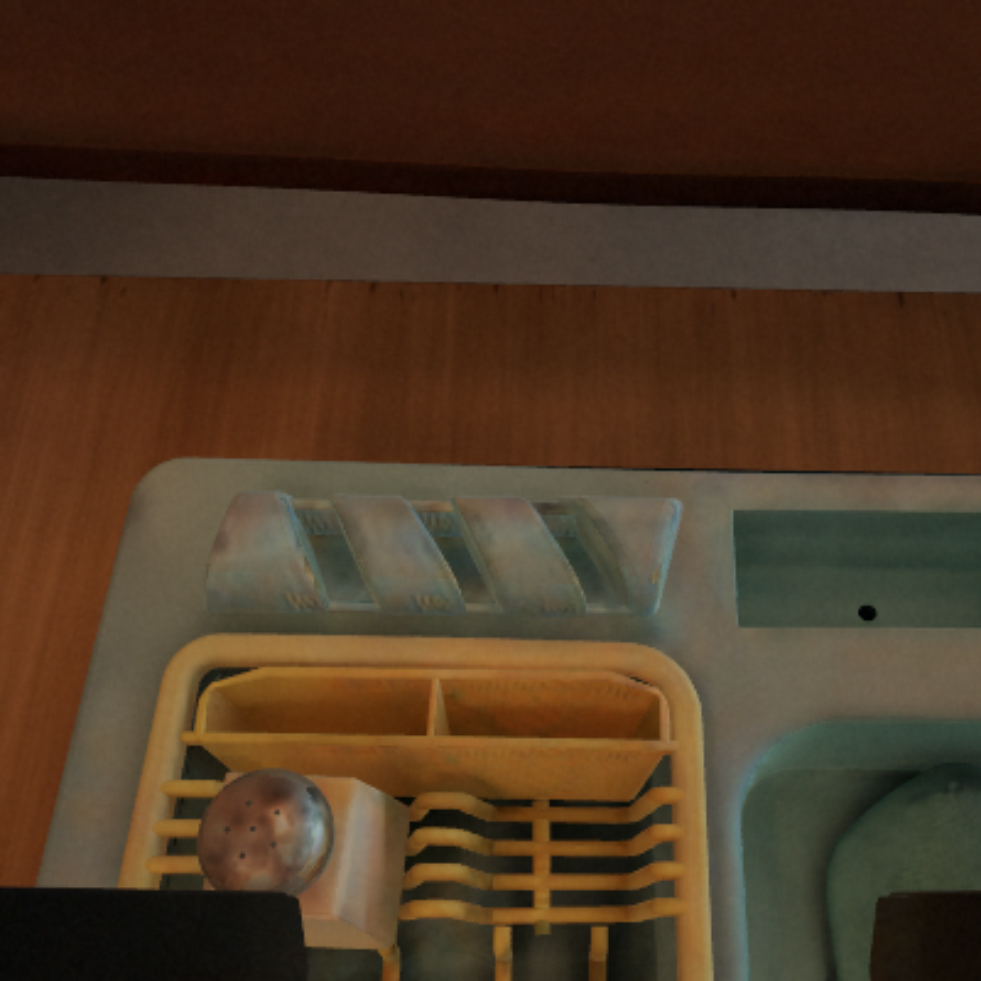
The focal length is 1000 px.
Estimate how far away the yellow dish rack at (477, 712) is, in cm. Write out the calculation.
Real size ≈ 13.1 cm
Edge pixels: (152, 727), (706, 819)
Size in pixels = √((706 - 152)² + (819 - 727)²) = 562 px
Distance from the camera = focal length · real size / size in pixels = 1000 · 13.1 / 562 = 23.3 cm
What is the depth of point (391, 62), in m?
0.32
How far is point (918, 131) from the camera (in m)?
0.32
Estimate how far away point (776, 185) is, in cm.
31.3
